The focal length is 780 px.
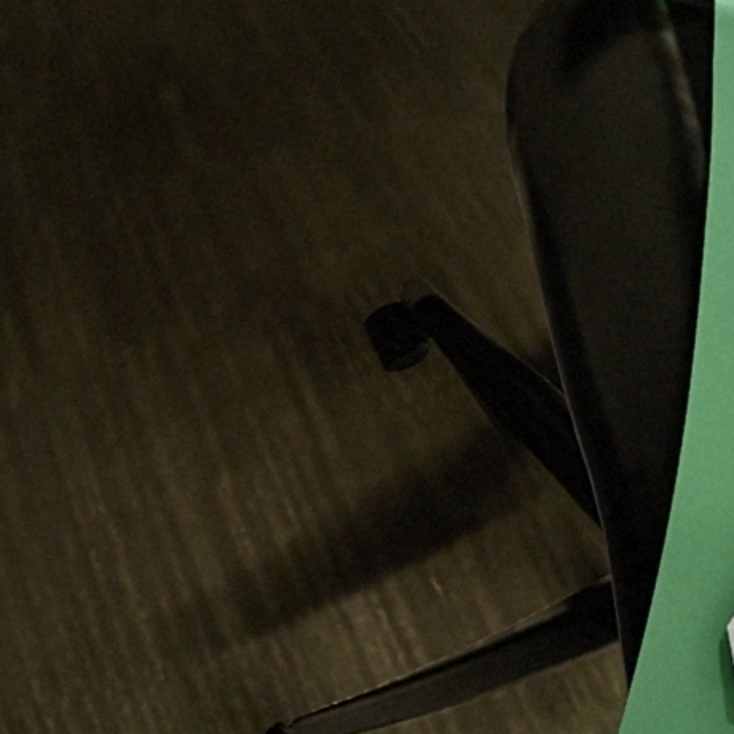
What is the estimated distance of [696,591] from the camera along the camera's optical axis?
0.697 feet

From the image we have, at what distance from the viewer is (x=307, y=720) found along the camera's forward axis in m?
0.565

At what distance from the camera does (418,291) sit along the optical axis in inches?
28.61

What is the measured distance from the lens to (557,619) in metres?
0.587

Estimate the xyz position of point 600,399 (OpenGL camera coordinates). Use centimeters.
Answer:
(8.4, -1.2, -27.2)

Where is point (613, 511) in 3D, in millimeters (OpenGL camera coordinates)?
(88, -52, -267)

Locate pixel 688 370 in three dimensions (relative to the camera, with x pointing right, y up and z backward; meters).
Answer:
(0.114, -0.003, -0.263)

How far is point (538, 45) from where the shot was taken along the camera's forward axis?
0.319 m

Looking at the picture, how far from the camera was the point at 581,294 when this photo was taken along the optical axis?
286mm

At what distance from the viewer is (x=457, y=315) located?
0.711 metres

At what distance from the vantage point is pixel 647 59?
1.035 ft

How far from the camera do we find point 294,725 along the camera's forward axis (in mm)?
564
